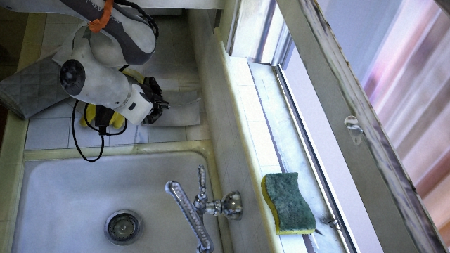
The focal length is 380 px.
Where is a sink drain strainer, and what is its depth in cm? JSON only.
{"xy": [118, 225], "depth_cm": 112.8}
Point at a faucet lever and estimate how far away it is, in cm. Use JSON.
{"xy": [202, 183], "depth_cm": 80.8}
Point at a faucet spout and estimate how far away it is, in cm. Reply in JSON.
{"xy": [173, 190], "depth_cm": 78.2}
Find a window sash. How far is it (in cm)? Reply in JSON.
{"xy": [365, 141], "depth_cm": 48.1}
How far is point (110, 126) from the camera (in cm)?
110.0
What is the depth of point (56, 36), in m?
1.304
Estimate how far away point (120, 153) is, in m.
1.065
